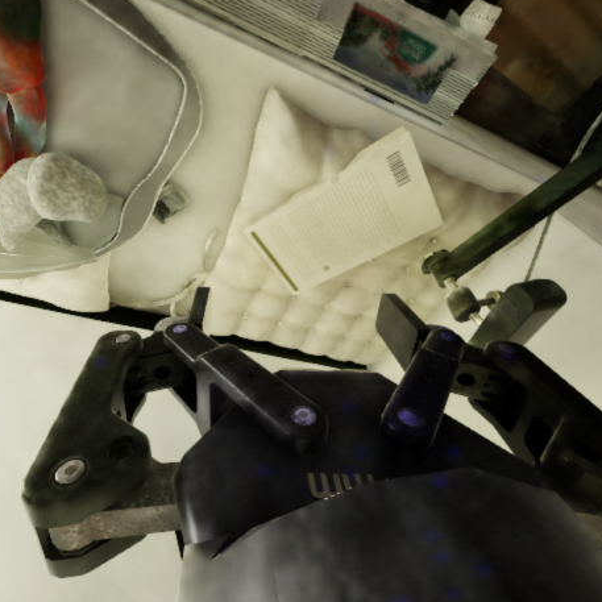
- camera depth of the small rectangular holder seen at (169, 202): 17.0 in.
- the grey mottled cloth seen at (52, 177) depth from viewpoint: 10.8 in.
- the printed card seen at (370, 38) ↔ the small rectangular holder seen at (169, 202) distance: 16.6 in.
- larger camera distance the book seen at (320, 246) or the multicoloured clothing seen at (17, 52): The book.
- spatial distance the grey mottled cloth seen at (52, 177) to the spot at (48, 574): 16.5 in.
